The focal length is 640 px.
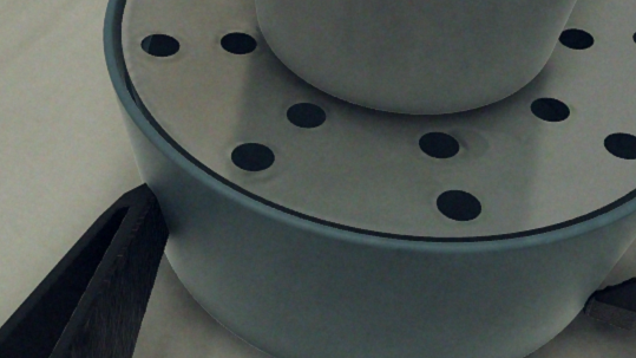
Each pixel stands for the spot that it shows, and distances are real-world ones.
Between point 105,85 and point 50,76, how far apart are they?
0.02 meters

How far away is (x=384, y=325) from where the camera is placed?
10.9 centimetres

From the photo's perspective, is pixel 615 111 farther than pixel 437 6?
Yes

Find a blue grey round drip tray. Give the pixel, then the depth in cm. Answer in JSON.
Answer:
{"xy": [351, 321], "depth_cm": 11.0}

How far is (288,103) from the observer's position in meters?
0.12

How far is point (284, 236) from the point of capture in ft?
0.32

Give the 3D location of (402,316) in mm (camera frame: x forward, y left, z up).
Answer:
(106, -14, -23)

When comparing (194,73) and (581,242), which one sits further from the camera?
(194,73)

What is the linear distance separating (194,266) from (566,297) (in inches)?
2.76

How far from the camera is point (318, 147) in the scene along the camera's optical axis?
0.11 metres

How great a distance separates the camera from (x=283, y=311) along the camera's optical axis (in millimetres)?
114

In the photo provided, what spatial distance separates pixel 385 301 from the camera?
103 mm

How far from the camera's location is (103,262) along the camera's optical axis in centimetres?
10.3

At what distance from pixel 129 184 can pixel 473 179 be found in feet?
0.31

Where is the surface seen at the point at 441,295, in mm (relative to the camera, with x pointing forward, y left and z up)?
(100, -20, -18)

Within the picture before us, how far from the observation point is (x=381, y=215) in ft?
0.32
